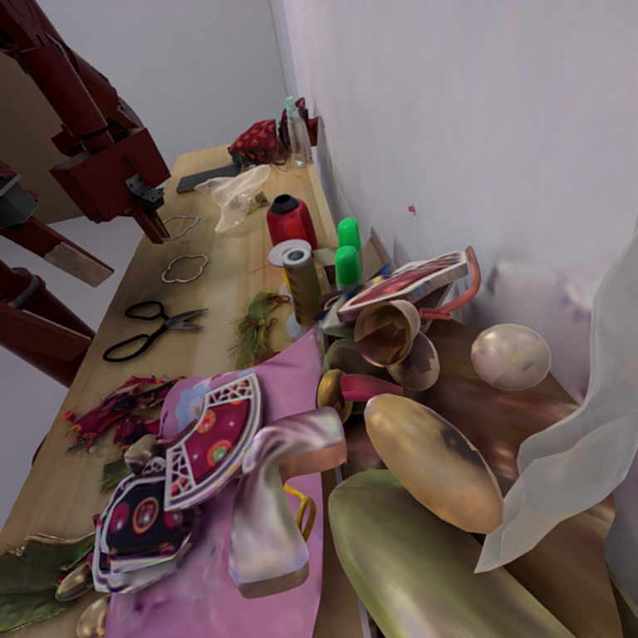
Operator: Which is closer: the red fan pendant at [206, 474], the spot at [540, 395]?
Robot: The spot at [540, 395].
Operator: Need to know the nearer one: the clear bottle at [296, 140] or the spot at [35, 636].
Robot: The spot at [35, 636].
Operator: Depth to the red patterned cloth at [255, 144], please.
Robot: Around 30.1 inches.
Operator: Would you say the black pendant at [128, 547] sits under 4 inches away from the camera? Write 1 for yes and 0 for no.
Robot: 0
Operator: What's the 3D distance the red fan pendant at [206, 474] to the clear bottle at [296, 140]?
Robot: Around 29.0 inches.
Operator: Estimate the distance from the camera to the spot at [327, 399].
Robot: Around 5.7 inches.
